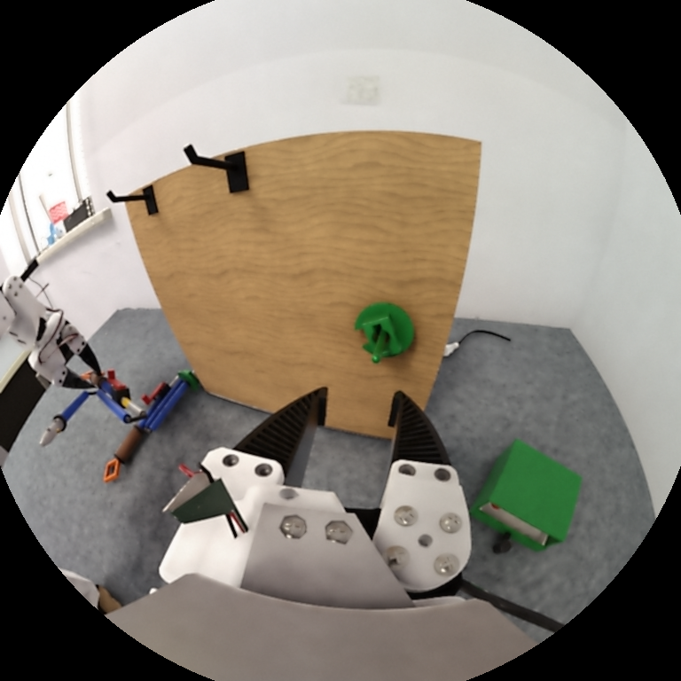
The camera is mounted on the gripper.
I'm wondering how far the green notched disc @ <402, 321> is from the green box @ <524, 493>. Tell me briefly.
0.182 m or so.
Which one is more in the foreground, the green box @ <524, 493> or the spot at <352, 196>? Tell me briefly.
the spot at <352, 196>
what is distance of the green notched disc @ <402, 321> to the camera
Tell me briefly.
Somewhere near 0.141 m.
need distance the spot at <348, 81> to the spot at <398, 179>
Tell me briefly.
approx 0.274 m
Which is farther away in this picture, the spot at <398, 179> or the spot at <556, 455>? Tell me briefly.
the spot at <556, 455>
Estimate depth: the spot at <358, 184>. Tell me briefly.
Roughly 0.103 m.
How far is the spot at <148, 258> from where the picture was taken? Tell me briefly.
0.170 m from the camera.
